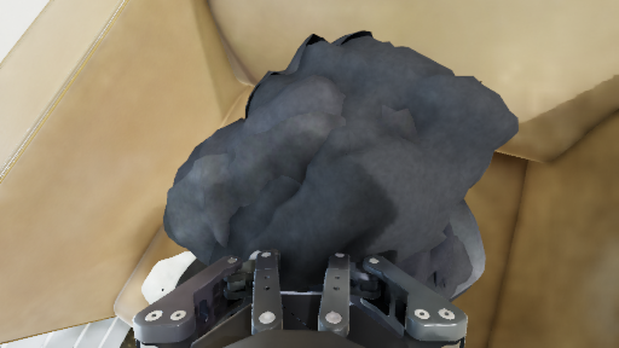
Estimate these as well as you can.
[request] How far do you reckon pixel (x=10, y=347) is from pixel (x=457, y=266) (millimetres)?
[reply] Approximately 728 millimetres.
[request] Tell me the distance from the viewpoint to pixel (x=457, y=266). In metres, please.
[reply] It's about 0.267 metres away.
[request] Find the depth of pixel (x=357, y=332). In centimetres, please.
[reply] Depth: 10.4 centimetres.
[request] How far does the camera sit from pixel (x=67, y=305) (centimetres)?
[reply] I'd say 38.5 centimetres.
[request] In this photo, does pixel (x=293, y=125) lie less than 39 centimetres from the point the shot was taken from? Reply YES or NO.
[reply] YES
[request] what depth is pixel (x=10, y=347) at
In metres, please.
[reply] 0.468 metres, roughly.
